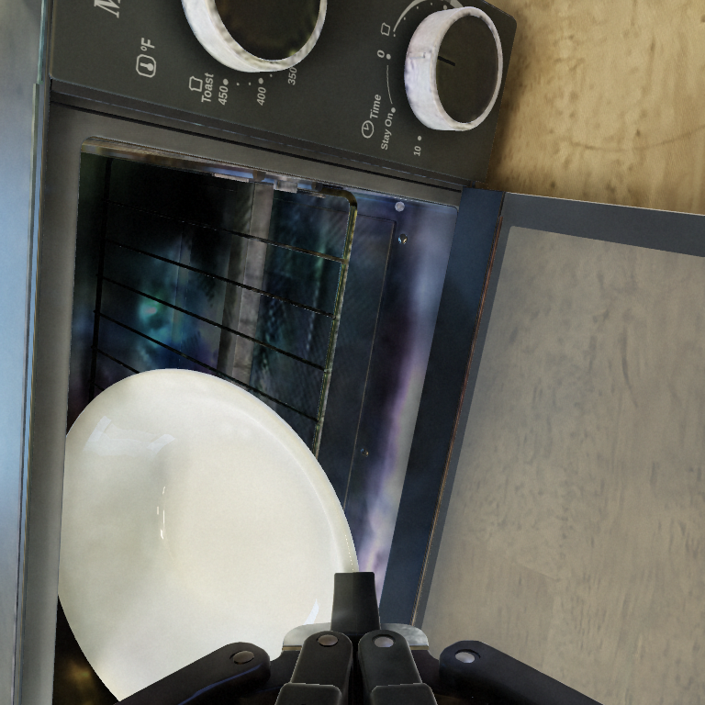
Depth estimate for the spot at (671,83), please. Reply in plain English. About 251 mm from the camera.
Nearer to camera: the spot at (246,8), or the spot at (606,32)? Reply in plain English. The spot at (246,8) is in front.
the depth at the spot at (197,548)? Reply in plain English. That's 256 mm.
